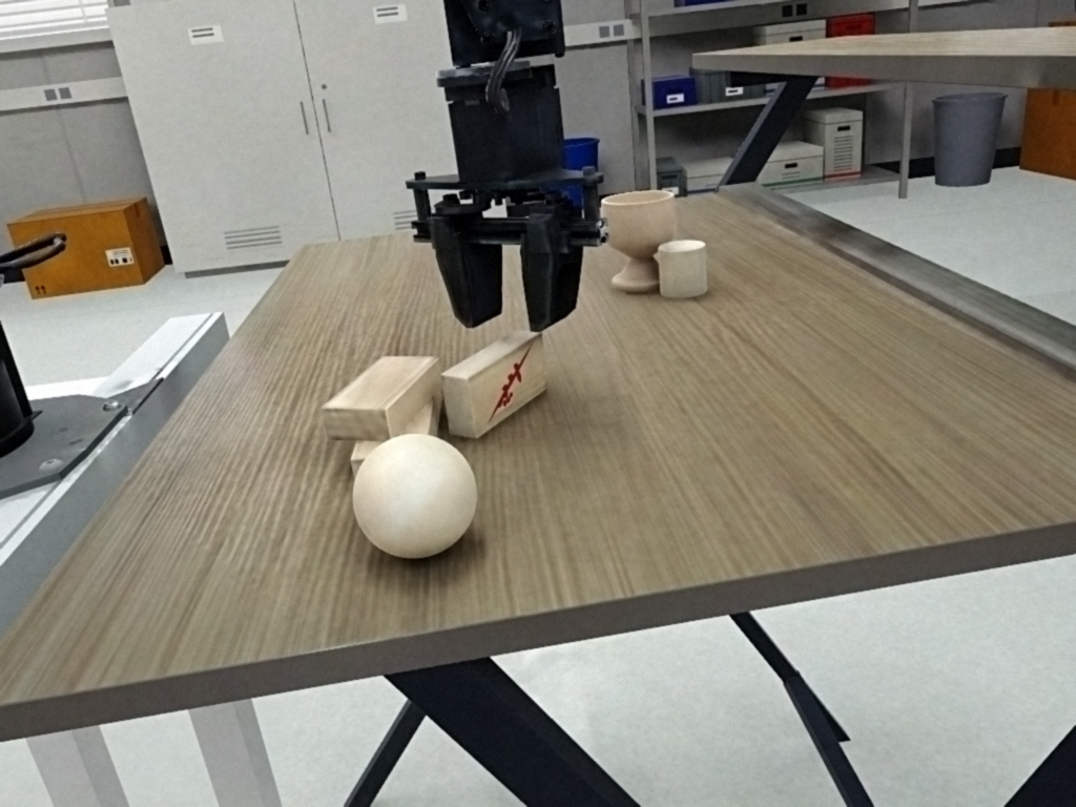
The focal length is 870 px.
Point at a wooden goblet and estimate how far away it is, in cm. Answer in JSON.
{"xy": [656, 226], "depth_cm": 54.0}
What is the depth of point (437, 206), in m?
0.381
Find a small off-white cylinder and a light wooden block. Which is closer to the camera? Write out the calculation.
Small off-white cylinder: at (676, 278), depth ≈ 53.5 cm
Light wooden block: at (498, 392), depth ≈ 38.6 cm
Comparison: 38.6 < 53.5
Closer: light wooden block
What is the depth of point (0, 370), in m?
0.429
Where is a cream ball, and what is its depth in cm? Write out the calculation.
Position in the image: (411, 474)
Endpoints: (353, 495), (476, 495)
Size in the image = 476 - 353 = 123 px
Actual size ≈ 4.0 cm
Depth = focal length · actual size / size in the image = 870 · 4.0 / 123 = 28.3 cm
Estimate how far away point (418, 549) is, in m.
0.277
